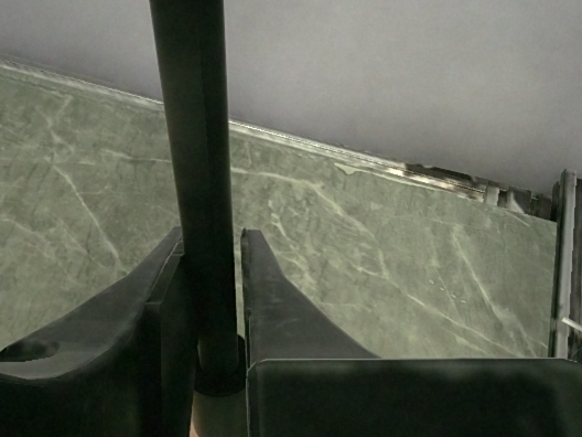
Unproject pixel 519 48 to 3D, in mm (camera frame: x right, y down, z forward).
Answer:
(190, -142, 518)

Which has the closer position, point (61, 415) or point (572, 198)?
point (61, 415)

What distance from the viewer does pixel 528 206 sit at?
22.77 inches

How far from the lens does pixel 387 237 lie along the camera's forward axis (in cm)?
52.7

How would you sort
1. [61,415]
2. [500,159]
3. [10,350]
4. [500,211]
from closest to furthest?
[61,415]
[10,350]
[500,211]
[500,159]

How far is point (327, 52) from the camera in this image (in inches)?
22.47

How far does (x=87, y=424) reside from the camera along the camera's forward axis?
6.4 centimetres

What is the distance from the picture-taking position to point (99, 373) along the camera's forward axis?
0.226ft

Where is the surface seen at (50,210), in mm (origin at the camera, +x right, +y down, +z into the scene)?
(-212, -7, 521)

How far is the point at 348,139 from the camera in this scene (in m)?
0.647

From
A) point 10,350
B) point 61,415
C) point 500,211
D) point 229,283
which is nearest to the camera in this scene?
point 61,415

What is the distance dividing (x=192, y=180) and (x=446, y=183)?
0.526m

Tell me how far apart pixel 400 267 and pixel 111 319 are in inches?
17.20

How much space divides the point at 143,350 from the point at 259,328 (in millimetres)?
22

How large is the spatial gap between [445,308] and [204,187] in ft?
1.368

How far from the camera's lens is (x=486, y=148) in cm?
60.7

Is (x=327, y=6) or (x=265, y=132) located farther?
(x=265, y=132)

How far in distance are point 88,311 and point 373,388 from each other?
0.069 meters

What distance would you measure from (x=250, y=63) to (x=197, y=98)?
534 mm

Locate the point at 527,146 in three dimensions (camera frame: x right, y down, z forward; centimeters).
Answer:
(22.7, -6.9, 59.2)

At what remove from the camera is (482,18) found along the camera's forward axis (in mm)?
506

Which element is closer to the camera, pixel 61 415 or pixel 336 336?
pixel 61 415

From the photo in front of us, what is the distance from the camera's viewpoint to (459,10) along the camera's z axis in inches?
19.94
